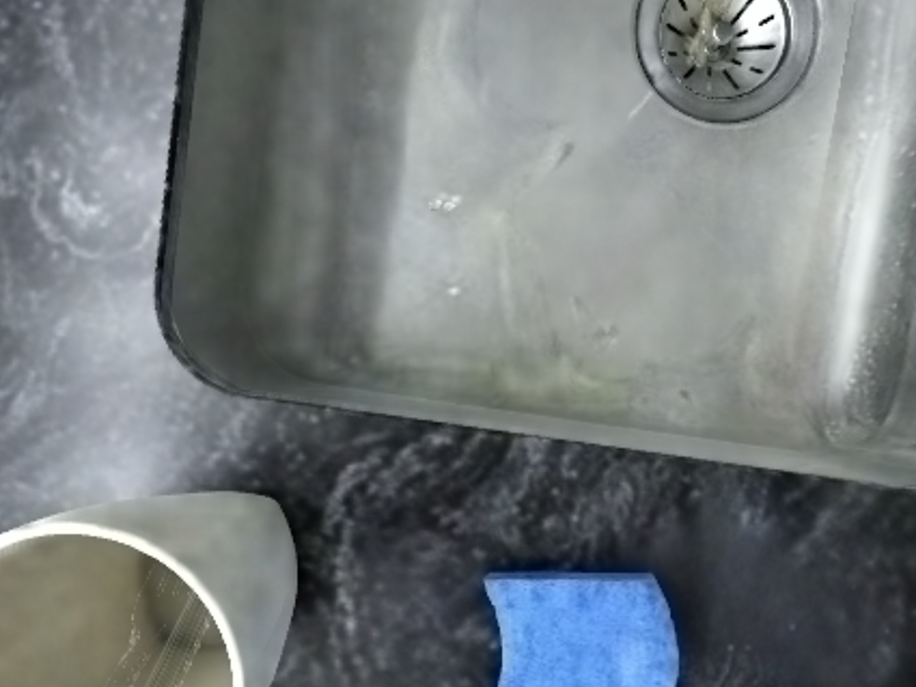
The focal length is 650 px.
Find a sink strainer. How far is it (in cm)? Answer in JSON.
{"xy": [729, 9], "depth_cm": 43.6}
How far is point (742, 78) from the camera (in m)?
0.43
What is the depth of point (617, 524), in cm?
28.7
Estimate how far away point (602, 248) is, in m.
0.42
